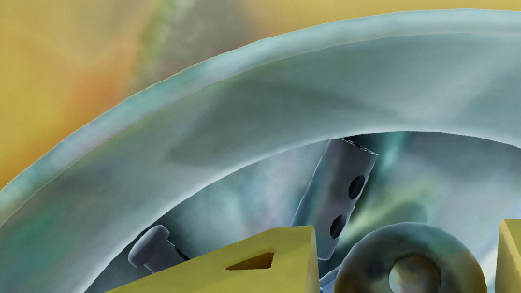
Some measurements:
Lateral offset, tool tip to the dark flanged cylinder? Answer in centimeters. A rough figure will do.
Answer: Left by 4 centimetres
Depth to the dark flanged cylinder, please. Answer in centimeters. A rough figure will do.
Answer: 13 centimetres
